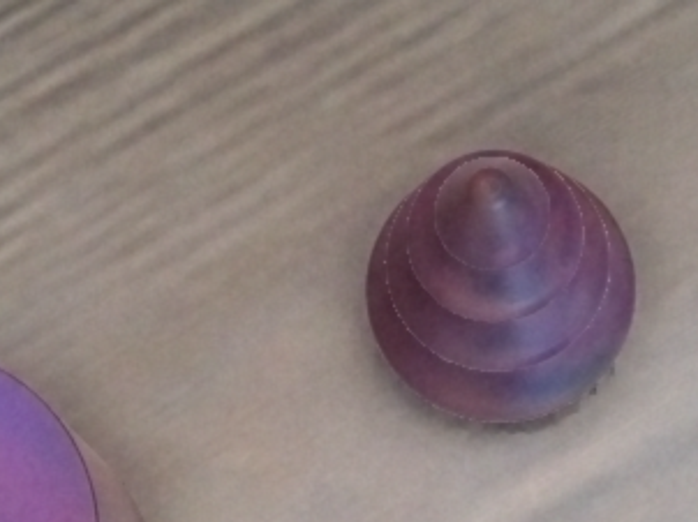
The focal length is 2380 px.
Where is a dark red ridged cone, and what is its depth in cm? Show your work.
Location: (472, 329)
Edge pixels: (381, 230), (621, 350)
Apparent size = sqrt((621 - 381)^2 + (350 - 230)^2) = 268 px
Physical size: about 3.5 cm
Depth = focal length * physical size / apparent size = 2380 * 3.5 / 268 = 31.1 cm
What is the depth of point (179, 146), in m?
0.321
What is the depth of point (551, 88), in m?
0.319
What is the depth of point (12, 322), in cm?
31.7
